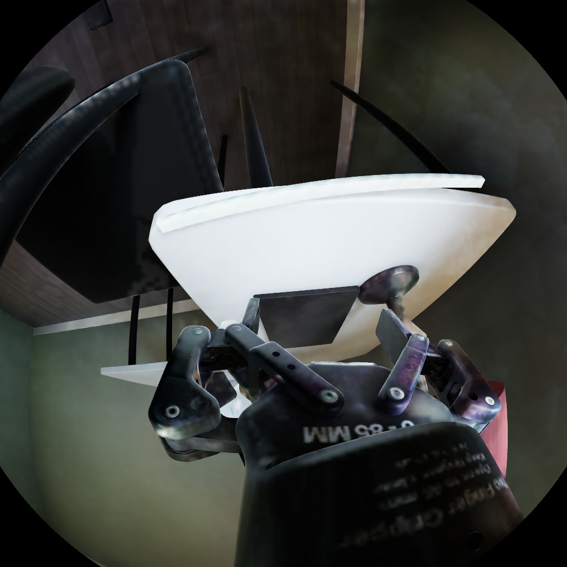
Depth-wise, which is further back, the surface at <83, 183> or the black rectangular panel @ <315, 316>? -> the black rectangular panel @ <315, 316>
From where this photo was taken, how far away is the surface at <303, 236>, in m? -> approx. 0.180 m
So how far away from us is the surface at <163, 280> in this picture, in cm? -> approx. 38.1 cm
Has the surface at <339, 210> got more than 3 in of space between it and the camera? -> yes
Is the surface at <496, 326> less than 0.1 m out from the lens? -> no
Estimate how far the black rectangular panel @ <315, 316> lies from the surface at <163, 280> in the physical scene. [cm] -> approx. 27.4 cm
